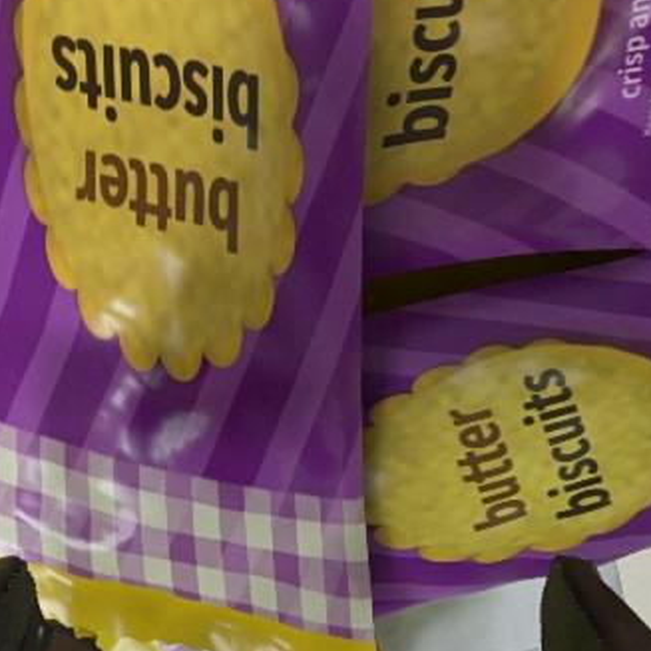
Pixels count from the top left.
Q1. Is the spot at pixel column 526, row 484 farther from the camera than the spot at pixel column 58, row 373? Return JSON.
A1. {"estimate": true}

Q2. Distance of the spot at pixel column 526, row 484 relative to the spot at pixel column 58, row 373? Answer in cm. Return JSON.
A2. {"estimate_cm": 9.5}

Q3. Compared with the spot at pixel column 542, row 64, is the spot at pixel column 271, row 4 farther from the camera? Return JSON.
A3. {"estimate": false}

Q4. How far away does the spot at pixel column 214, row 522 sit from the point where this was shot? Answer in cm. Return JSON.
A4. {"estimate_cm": 12.7}

